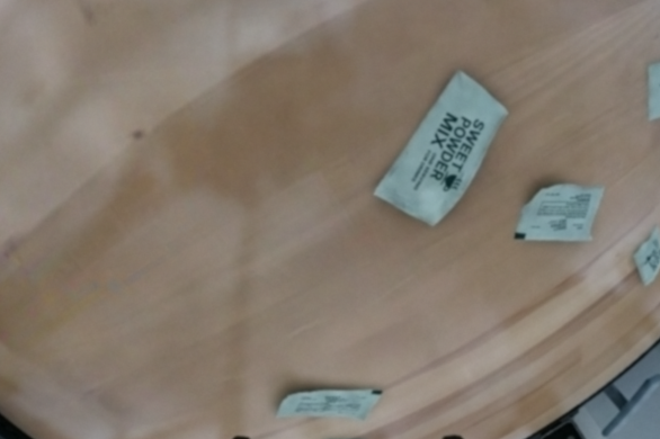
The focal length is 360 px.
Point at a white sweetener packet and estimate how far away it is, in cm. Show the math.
Location: (463, 140)
Opposite edges: (405, 211), (487, 92)
Apparent span = sqrt((487 - 405)^2 + (211 - 92)^2) = 145 px
Actual span: about 5.9 cm
Depth = focal length * actual span / apparent span = 360 * 5.9 / 145 = 14.6 cm
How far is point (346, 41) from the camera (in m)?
0.120
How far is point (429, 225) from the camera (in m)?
0.157
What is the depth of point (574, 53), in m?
0.135
